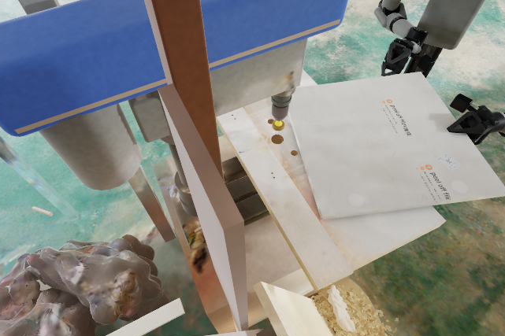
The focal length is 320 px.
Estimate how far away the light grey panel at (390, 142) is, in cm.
86.9
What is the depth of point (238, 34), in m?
0.503
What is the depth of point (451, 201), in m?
0.761
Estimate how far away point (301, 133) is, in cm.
90.5
